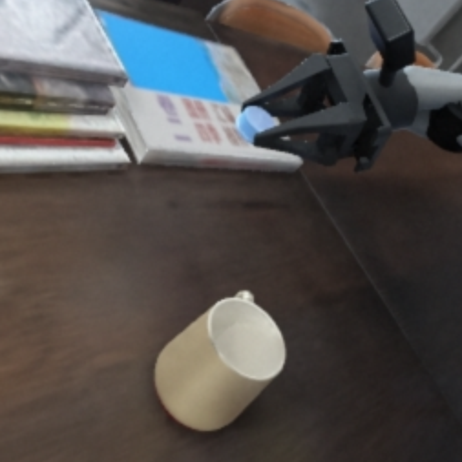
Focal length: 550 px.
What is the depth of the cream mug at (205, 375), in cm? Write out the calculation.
Actual span: about 11.9 cm
Edges: (169, 412), (268, 314)
Apparent span = sqrt((268 - 169)^2 + (412 - 314)^2) = 139 px
Distance from the camera = focal length * actual span / apparent span = 550 * 11.9 / 139 = 47.1 cm
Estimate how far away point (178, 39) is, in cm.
89.0
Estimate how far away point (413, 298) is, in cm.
88.0
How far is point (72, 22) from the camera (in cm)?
65.8
